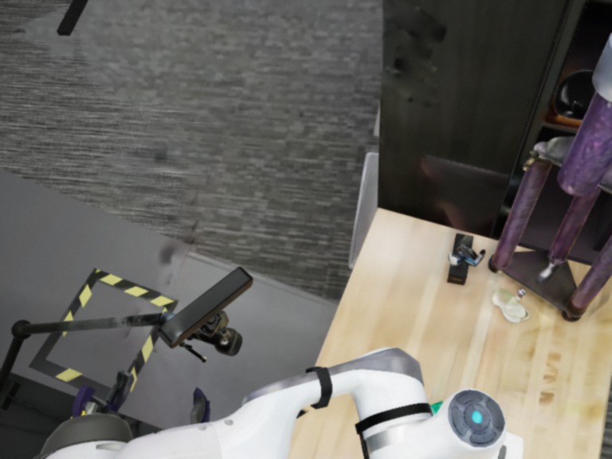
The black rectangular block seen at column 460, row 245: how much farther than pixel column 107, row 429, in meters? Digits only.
0.665
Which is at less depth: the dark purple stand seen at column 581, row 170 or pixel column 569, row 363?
dark purple stand seen at column 581, row 170
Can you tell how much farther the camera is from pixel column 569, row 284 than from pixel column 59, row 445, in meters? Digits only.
0.665
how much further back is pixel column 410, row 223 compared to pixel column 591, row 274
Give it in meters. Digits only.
0.334
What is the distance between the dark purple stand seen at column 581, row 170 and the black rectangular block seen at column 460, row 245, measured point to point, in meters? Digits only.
0.463
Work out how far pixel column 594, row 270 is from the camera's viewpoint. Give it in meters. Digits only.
1.161
